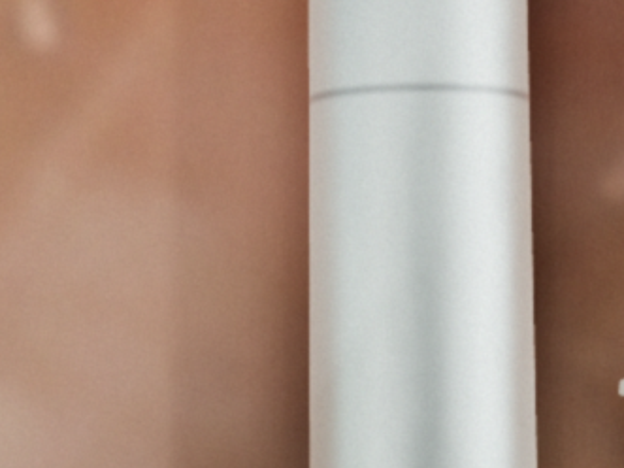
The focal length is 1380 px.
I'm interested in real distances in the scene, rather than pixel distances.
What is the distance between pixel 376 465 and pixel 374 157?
0.023m

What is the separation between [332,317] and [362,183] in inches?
0.43

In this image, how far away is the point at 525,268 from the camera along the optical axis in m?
0.111

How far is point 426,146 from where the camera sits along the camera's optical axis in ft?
0.348

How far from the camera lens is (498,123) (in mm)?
108

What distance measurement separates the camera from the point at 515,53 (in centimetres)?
11.0

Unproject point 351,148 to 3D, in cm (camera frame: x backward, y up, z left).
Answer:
(-10.8, 0.7, -0.3)

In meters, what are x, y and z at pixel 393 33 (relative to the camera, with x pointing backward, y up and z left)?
(-0.107, 0.016, -0.006)

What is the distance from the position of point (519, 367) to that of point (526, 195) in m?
0.014

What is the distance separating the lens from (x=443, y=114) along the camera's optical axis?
0.106m

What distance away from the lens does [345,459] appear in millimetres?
108

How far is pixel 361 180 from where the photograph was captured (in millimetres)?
108

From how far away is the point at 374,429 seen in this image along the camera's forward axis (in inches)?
4.20

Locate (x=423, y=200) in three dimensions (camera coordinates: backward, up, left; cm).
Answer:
(-10.6, 0.3, -0.9)

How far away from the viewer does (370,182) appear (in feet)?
0.352

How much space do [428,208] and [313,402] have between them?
19 mm
